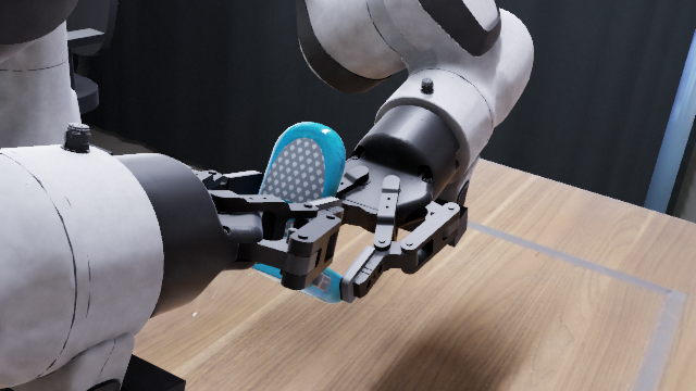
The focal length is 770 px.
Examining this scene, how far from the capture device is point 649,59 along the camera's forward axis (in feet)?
6.76

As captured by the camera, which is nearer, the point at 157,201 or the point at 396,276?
the point at 157,201

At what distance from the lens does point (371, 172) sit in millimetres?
591

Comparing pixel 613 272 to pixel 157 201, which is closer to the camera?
pixel 157 201

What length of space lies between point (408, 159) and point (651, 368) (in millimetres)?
358

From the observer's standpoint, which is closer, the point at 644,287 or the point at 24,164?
the point at 24,164

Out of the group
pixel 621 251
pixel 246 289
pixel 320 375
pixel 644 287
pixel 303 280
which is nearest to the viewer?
pixel 303 280

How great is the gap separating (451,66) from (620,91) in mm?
1638

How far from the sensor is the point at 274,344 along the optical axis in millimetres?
726

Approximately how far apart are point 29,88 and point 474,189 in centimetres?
59.3

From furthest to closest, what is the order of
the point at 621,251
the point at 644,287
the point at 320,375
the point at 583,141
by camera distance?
1. the point at 583,141
2. the point at 621,251
3. the point at 644,287
4. the point at 320,375

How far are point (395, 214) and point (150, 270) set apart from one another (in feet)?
0.90

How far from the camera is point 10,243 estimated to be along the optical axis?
0.25 metres

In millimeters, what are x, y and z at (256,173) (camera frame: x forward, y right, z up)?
(478, -57, 14)

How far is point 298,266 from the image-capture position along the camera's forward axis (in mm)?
360

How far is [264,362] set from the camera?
2.302 feet

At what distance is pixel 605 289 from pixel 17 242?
0.75 metres

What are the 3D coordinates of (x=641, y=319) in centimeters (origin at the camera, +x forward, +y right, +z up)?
(82.4, 31.4, -13.3)

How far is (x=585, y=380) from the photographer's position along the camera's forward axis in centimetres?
72.1

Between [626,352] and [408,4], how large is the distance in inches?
16.26

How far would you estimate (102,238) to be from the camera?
277 millimetres

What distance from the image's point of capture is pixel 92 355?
11.34 inches

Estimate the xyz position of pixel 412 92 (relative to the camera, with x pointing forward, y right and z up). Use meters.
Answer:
(0.614, 0.052, 0.082)
